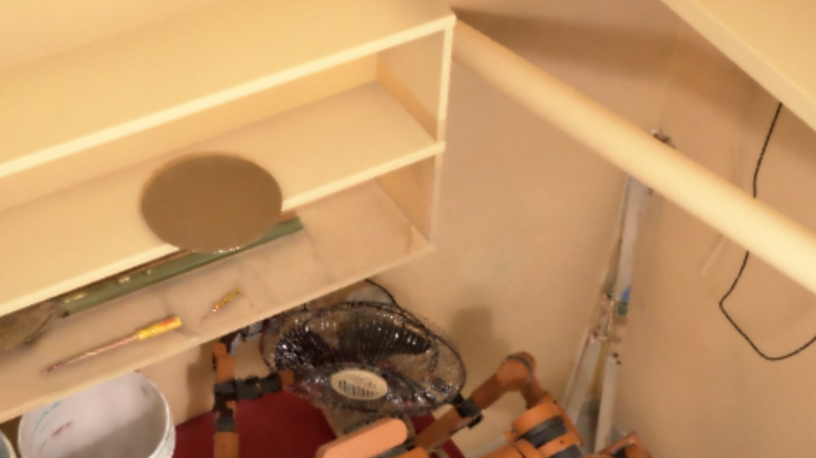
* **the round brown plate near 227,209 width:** 0.25 m
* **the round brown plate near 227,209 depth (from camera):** 2.39 m
